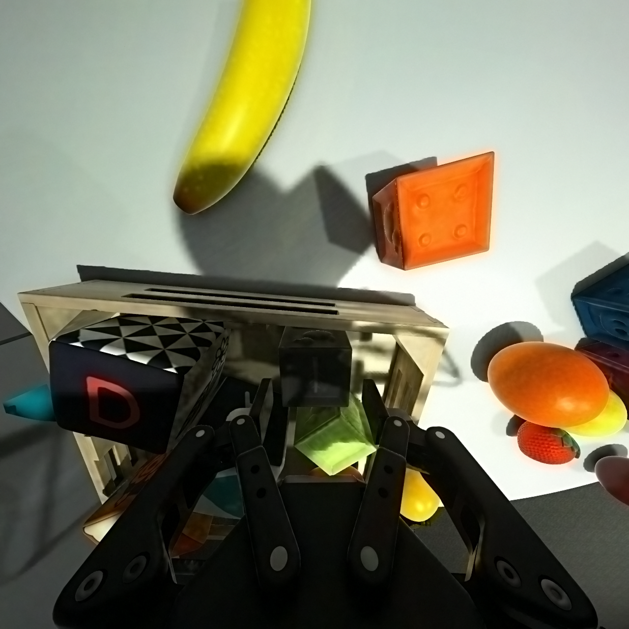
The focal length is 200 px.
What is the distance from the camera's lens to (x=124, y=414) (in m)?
0.13

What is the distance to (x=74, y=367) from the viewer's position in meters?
0.12

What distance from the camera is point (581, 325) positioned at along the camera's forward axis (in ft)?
0.67

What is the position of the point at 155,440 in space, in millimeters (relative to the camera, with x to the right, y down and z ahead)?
(-109, 86, 139)

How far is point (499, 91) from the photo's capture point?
5.70 inches

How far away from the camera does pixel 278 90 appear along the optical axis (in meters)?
0.12

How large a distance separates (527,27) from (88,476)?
5.159 ft

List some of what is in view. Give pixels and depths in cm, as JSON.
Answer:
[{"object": "gray cube", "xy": [305, 369], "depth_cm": 15.8}, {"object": "orange fruit", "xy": [558, 399], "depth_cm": 15.3}, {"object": "orange cube", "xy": [424, 217], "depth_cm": 12.5}, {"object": "banana", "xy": [265, 34], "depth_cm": 10.8}]

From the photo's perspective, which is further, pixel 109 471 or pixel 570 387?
pixel 109 471

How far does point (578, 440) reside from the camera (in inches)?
10.11

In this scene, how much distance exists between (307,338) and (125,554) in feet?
0.42

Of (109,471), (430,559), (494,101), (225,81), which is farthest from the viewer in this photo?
(109,471)

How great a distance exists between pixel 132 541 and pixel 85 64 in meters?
0.27

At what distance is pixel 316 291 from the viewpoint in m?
0.19

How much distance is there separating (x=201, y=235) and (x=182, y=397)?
0.426 feet

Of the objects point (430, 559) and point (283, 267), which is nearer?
point (430, 559)

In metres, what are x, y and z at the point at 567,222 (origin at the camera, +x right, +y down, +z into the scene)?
(0.215, -0.078, 0.173)

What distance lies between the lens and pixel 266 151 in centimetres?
15.6
